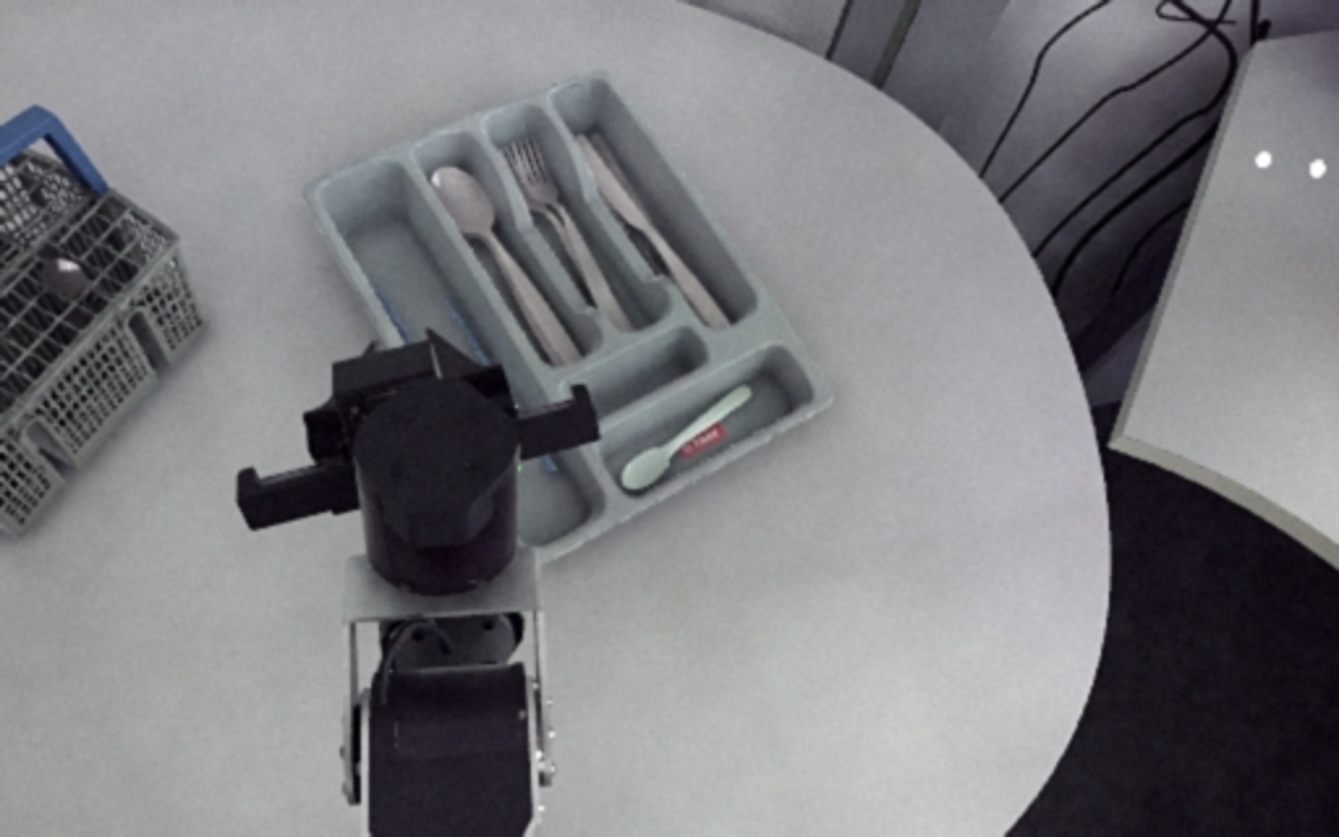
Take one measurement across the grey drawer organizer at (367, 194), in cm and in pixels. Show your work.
True size ≈ 35.6 cm
Edges: (447, 125), (687, 483)
Apparent size = √((687 - 447)² + (483 - 125)²) = 431 px
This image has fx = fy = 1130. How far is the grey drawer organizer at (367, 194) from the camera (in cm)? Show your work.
Depth = focal length × true size / apparent size = 1130 × 35.6 / 431 = 93.3 cm
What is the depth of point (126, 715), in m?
0.756
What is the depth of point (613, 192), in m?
0.978
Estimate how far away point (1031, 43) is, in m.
1.186
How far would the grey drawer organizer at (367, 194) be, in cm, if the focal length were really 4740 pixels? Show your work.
Depth = focal length × true size / apparent size = 4740 × 35.6 / 431 = 391.5 cm
